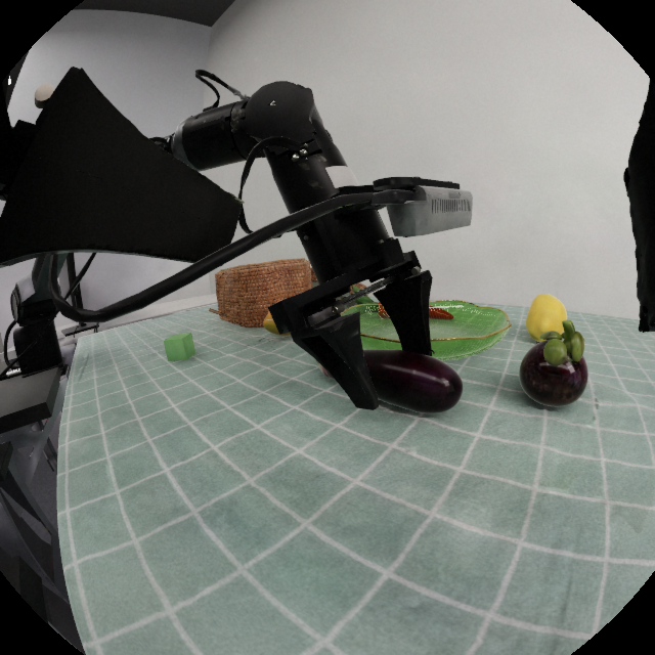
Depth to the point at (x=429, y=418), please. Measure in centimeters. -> 19 cm
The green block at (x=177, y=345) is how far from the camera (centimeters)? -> 37 cm
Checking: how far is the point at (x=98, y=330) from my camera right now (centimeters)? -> 74 cm
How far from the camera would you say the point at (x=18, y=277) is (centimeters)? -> 76 cm
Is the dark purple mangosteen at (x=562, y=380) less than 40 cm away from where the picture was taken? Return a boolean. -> true
